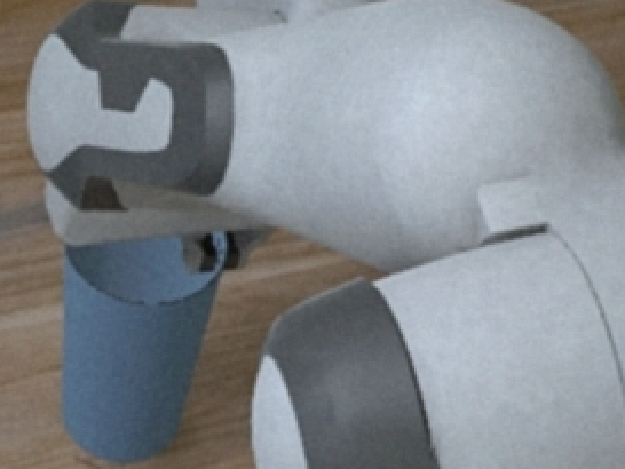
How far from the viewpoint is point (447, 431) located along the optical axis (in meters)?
0.831

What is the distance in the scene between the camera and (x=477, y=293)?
851mm

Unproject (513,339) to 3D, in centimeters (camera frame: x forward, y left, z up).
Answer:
(83.9, -6.4, -3.3)

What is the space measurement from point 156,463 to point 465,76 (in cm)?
74.4

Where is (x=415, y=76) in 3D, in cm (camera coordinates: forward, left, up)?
(90.4, -3.5, 5.4)

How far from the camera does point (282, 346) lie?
85.6 centimetres

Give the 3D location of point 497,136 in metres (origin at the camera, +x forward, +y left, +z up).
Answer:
(0.893, -0.063, 0.033)

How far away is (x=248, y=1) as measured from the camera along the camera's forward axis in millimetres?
1268

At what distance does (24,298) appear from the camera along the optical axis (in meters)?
1.675

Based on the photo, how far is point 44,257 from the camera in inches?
66.75

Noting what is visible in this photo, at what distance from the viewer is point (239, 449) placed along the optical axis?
5.276 ft

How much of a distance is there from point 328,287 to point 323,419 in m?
0.853

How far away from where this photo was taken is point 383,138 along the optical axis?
2.978ft

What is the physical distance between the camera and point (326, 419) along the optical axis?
832mm
